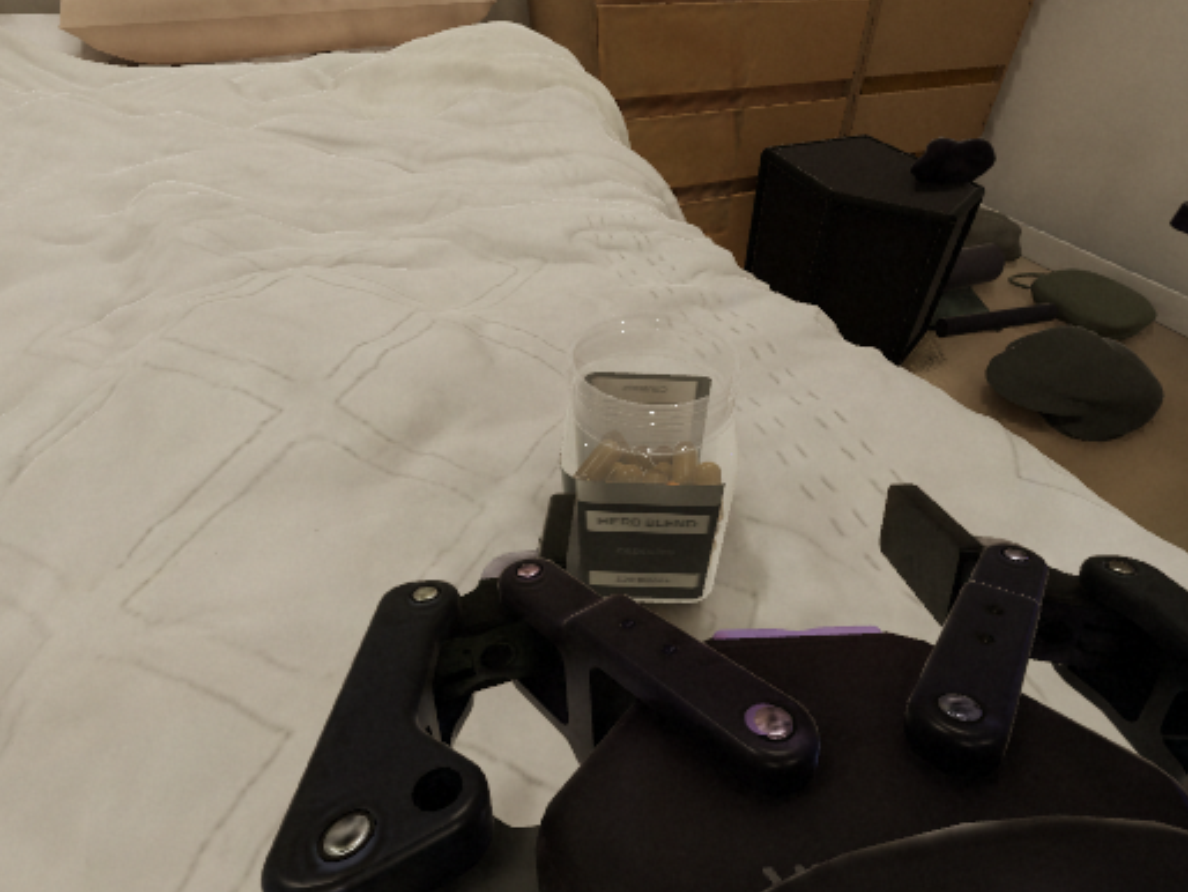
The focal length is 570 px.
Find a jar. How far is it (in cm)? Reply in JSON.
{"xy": [662, 474], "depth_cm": 19.8}
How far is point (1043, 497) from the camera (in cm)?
27.2
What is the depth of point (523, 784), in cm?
17.7
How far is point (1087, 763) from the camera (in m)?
0.075
